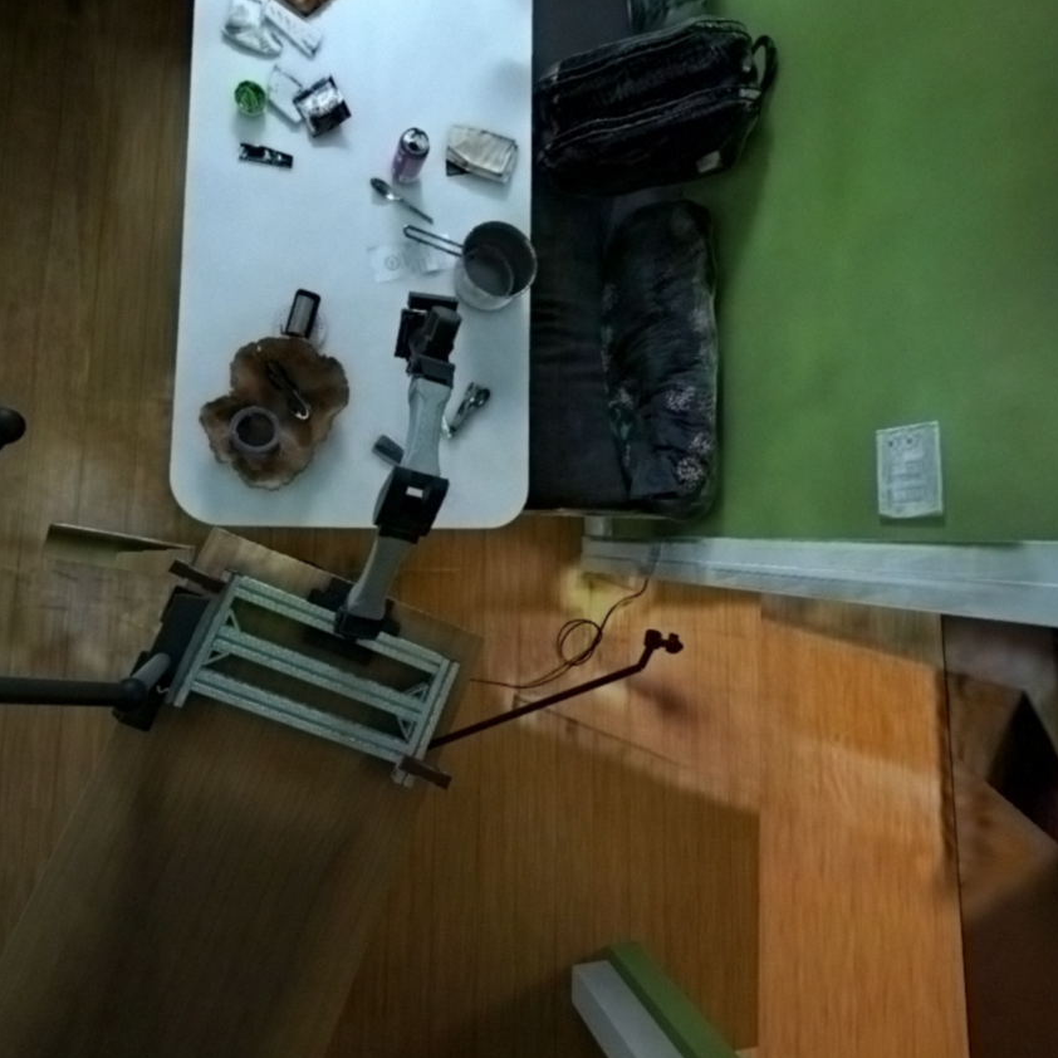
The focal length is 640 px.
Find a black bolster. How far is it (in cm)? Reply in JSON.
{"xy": [671, 470], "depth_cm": 158.0}
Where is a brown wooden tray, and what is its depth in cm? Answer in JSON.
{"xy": [299, 449], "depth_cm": 129.6}
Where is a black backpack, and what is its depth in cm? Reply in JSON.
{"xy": [586, 133], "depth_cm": 158.0}
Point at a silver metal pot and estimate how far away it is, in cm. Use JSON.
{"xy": [503, 270], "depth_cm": 149.1}
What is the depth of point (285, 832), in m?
1.24
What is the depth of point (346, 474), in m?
1.35
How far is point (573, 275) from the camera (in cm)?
178.7
